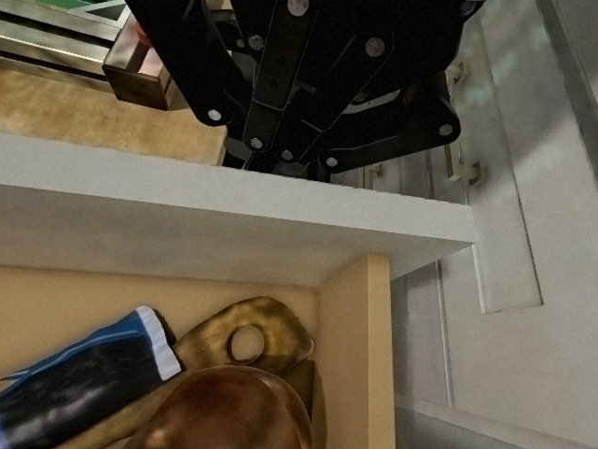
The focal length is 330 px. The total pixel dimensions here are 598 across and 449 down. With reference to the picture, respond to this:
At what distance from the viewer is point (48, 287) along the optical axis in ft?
0.825

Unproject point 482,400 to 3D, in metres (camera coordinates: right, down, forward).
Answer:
(0.150, 0.140, 0.260)

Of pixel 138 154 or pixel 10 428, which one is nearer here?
pixel 138 154

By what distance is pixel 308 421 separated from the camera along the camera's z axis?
0.600 feet

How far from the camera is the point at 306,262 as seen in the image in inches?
7.69

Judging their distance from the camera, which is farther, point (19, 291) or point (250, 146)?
point (19, 291)

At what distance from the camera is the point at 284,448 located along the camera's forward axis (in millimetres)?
209

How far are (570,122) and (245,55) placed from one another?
243 mm

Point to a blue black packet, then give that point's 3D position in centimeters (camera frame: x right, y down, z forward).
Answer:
[25,407], at (-14.0, 9.4, 21.6)

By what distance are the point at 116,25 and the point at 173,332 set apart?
0.777 feet

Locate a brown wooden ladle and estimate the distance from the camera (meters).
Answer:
(236, 434), 0.230 meters

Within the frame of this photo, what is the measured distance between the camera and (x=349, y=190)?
0.138m

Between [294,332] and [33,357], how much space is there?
0.511 ft

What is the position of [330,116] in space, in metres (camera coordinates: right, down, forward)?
(0.012, -0.039, 0.114)

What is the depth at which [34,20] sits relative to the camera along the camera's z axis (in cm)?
25.9

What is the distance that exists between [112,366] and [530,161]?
312 mm

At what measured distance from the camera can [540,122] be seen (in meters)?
0.216

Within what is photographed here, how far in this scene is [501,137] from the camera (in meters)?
0.262

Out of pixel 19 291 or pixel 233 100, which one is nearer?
pixel 233 100
